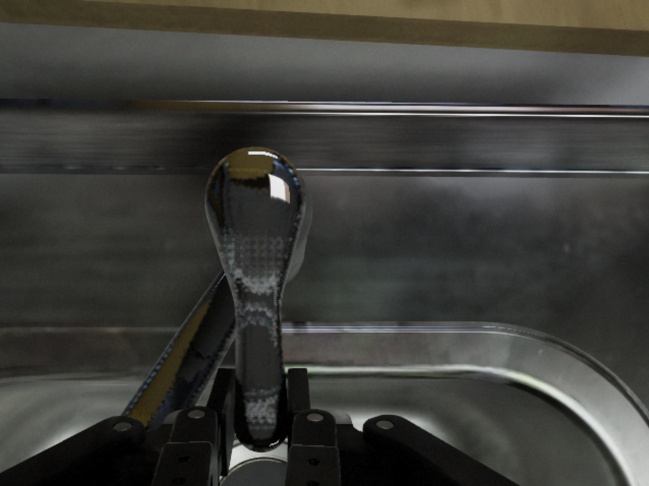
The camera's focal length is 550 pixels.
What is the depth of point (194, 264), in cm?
30.4
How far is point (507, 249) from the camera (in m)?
0.307
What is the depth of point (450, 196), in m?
0.311
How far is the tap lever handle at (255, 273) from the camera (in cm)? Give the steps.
Real size ~ 11.0 cm
Endpoints: (255, 147), (255, 451)
Size in pixels = 451 - 147 = 304 px
Distance from the camera = focal length * real size / size in pixels = 550 * 11.0 / 304 = 19.9 cm
